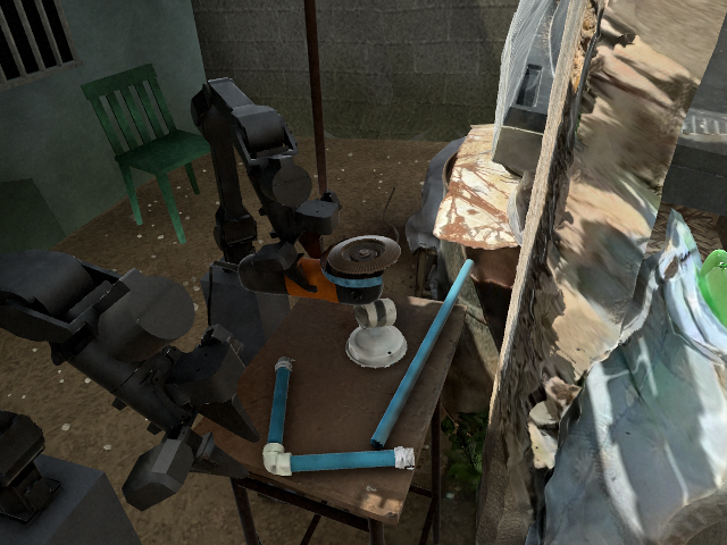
How far is the long blue pipe @ (423,355) away from the surface at (276,179) (centimetres)? No need to be exact.
=> 41
The white lamp holder @ (370,346) is how far from the pale blue-grey sack @ (691,428) (centimetres)? No need to be exact.
=> 50
How far are the surface at (140,402) and the surface at (487,165) from each other (centimetres)? No need to be exact.
=> 110
need distance the surface at (460,152) to the surface at (378,270)
Measure in centimetres. No need to be exact.
=> 80
Is the camera closer to the surface at (460,152) than to the long blue pipe @ (423,355)?
=> no
Let me know the depth of the white lamp holder @ (370,346). Measure in centimetres. No need to be exact.
=> 93
the depth at the pale blue-grey sack @ (691,428) (centimetres)? No need to be exact.
=> 78
